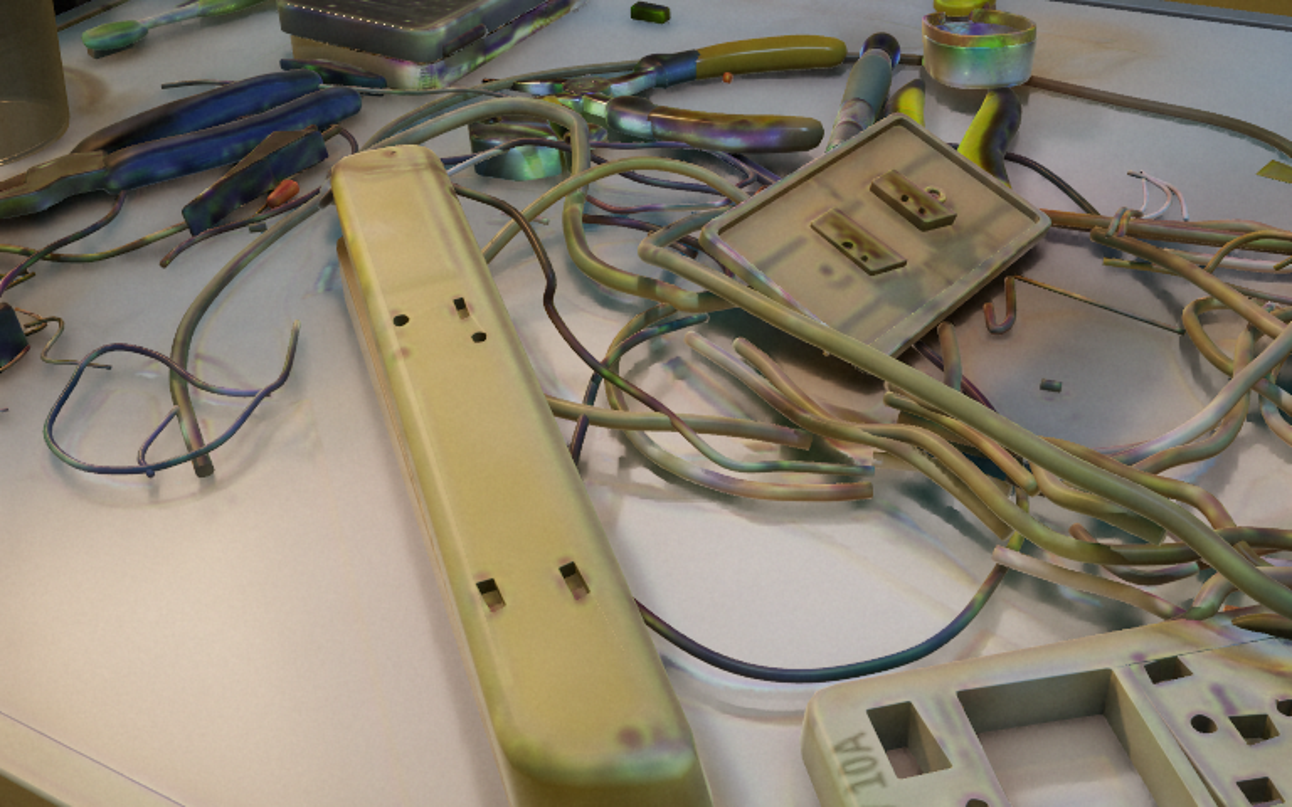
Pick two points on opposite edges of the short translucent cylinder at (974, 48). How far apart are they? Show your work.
Actual size ≈ 4.7 cm
Edge pixels: (923, 48), (1035, 48)
Size in the image = 1035 - 923 = 112 px
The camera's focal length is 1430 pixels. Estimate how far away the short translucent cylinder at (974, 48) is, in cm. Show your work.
Distance from the camera = focal length × actual size / size in the image = 1430 × 4.7 / 112 = 60.0 cm
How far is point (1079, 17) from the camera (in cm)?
67.3
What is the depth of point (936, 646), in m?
0.332
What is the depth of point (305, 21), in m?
0.643
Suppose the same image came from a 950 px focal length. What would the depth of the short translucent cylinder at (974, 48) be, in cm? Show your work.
Distance from the camera = focal length × actual size / size in the image = 950 × 4.7 / 112 = 39.9 cm
